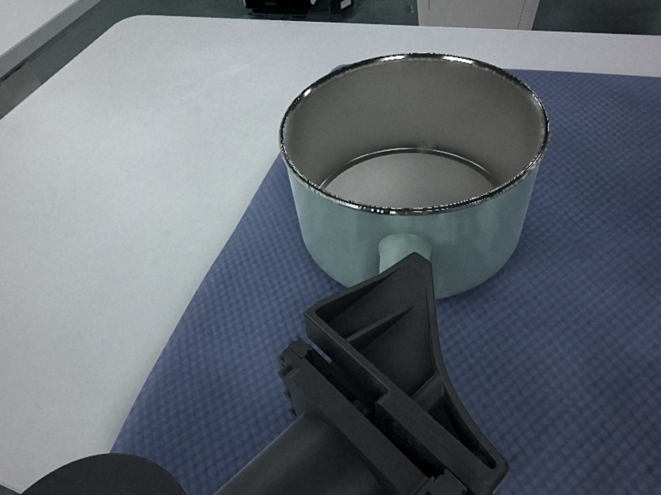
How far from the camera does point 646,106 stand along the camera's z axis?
439mm

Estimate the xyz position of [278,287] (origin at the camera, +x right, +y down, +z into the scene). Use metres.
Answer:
(-0.038, 0.029, 0.354)

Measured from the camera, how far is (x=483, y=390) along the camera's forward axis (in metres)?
0.29

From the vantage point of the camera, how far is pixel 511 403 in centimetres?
28.3

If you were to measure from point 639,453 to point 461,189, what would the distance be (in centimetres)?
21.0

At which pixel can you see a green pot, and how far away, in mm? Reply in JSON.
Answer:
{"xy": [464, 130], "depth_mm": 397}

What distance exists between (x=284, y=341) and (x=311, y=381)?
0.13m

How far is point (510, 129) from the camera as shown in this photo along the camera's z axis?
0.35 m

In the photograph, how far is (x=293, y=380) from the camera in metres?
0.20

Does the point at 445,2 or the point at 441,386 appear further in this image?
the point at 445,2

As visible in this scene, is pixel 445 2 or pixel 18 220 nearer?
pixel 18 220

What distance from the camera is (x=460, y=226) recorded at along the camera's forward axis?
0.28 meters

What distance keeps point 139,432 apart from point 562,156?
1.237ft

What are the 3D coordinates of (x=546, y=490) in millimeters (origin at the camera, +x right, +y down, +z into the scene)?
(109, 123, 253)

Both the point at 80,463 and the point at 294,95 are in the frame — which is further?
the point at 294,95

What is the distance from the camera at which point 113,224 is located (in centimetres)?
43.8

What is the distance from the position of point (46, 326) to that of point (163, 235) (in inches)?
4.51

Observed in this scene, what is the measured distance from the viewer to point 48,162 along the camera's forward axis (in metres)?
0.51
